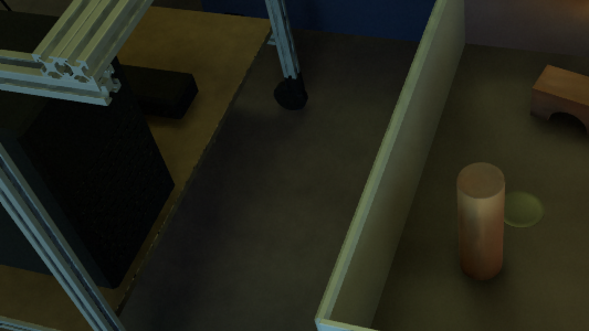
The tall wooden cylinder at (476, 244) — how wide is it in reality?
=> Maybe 29 mm.
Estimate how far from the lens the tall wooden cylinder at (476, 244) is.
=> Looks like 528 mm.
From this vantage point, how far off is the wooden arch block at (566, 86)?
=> About 622 mm from the camera.
